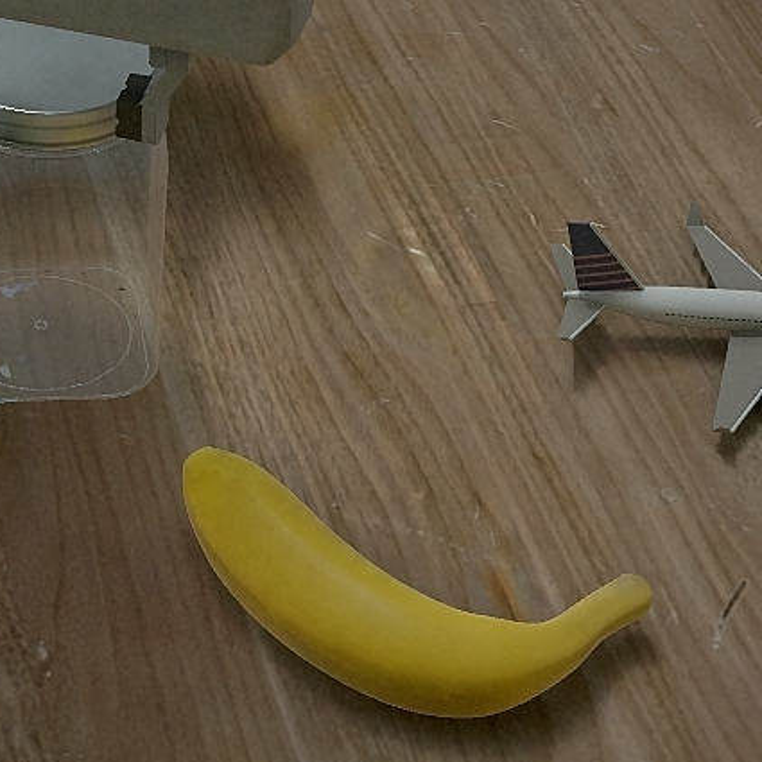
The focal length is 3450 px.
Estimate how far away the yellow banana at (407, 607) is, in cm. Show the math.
Real span ≈ 13.7 cm
Endpoints: (201, 545), (583, 661)
Span in the image = √((583 - 201)² + (661 - 545)²) = 399 px
Depth = focal length · real span / span in the image = 3450 · 13.7 / 399 = 118.5 cm
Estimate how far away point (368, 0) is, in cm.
149.1
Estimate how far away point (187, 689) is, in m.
1.168
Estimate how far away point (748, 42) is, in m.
1.474
